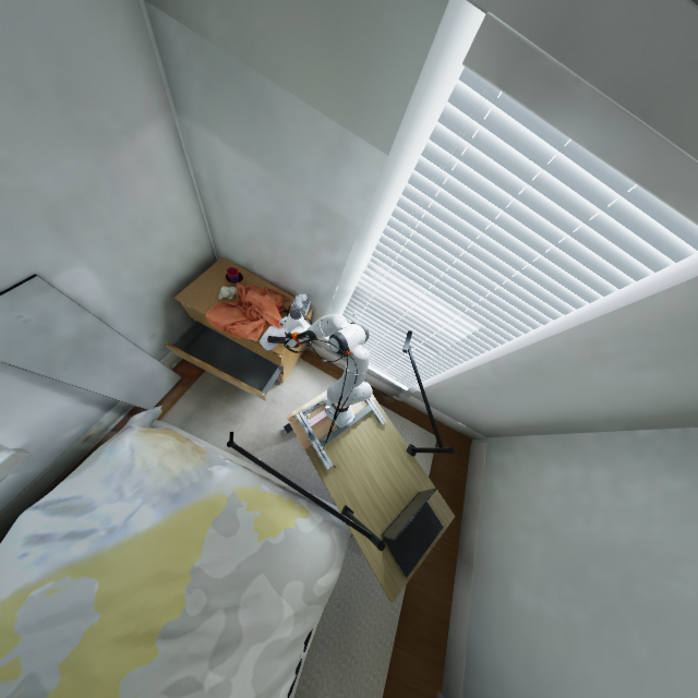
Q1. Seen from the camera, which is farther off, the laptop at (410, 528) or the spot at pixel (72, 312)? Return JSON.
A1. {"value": "laptop at (410, 528)"}

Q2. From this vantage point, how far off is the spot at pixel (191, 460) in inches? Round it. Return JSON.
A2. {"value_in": 49}

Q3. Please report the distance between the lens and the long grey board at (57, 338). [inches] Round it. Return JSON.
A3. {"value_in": 40}

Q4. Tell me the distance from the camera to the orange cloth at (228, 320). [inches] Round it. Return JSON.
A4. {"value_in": 58}

